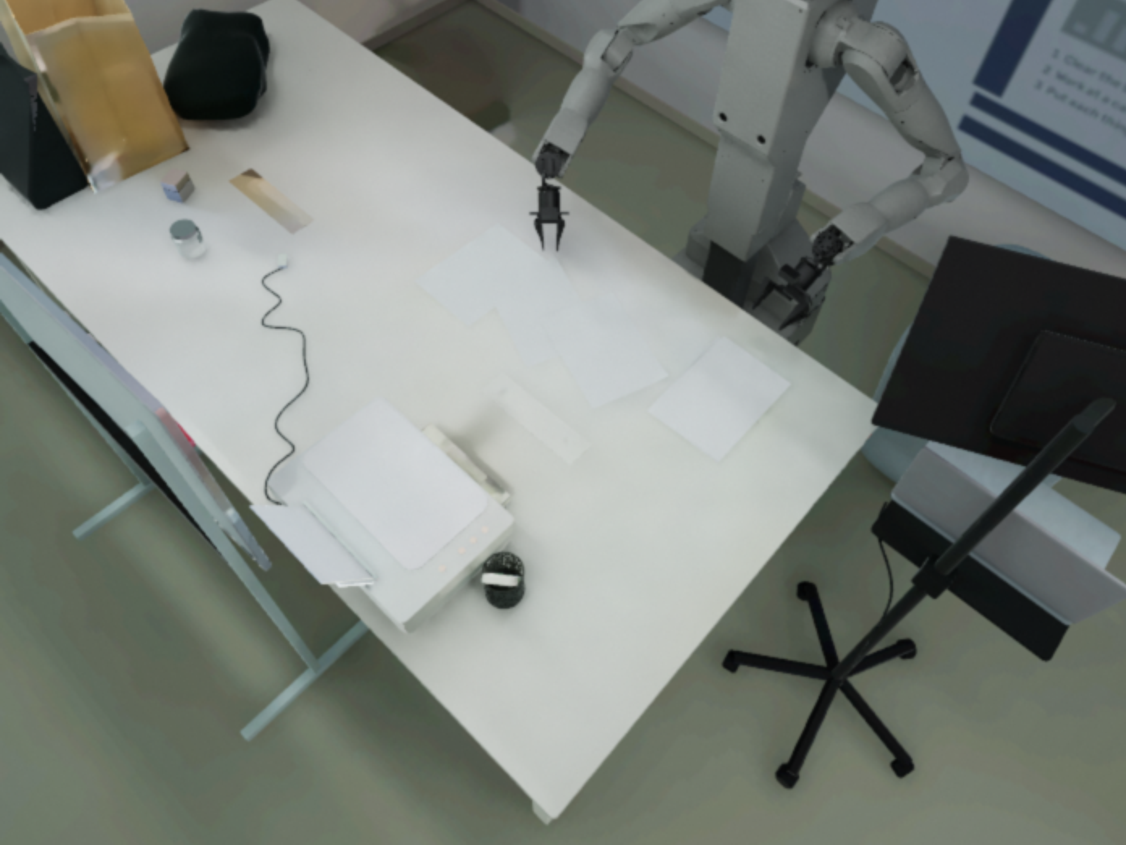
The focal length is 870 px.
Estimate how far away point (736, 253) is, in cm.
258.9
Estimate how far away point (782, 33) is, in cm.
193.2
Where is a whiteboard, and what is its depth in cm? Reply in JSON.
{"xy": [162, 468], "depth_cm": 140.4}
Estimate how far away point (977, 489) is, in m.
1.57
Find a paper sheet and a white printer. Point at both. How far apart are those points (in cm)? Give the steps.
Paper sheet: pixel (528, 298), depth ≈ 225.0 cm
White printer: pixel (426, 541), depth ≈ 168.8 cm
Gap in the image plane ≈ 51.7 cm
Depth gap = 225.0 − 168.8 = 56.2 cm
Distance = √(gap in the image plane² + depth gap²) = √(51.7² + 56.2²) = 76.4 cm
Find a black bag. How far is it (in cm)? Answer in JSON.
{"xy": [222, 55], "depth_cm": 254.2}
